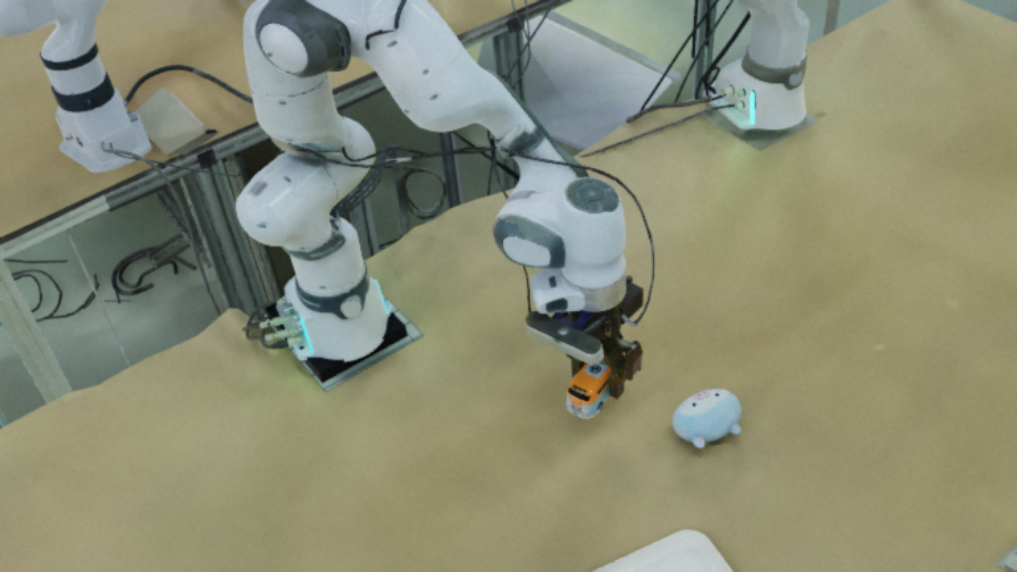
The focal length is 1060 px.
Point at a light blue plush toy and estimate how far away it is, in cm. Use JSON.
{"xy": [695, 428], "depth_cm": 159.2}
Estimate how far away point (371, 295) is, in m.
1.773
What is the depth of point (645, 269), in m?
1.927
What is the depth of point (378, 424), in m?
1.705
